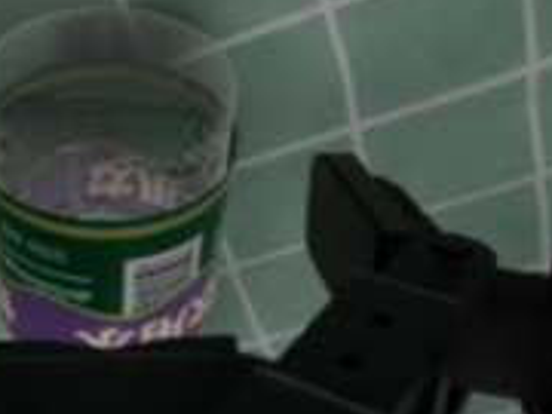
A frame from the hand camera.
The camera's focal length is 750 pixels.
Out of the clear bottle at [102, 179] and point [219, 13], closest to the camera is the clear bottle at [102, 179].
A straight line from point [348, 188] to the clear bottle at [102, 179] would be 0.044 metres long.
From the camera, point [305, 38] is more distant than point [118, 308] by 0.036 metres.
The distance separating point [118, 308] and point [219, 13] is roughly 0.078 metres.
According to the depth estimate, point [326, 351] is 0.081 metres from the camera.
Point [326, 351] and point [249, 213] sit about 0.152 metres from each other.
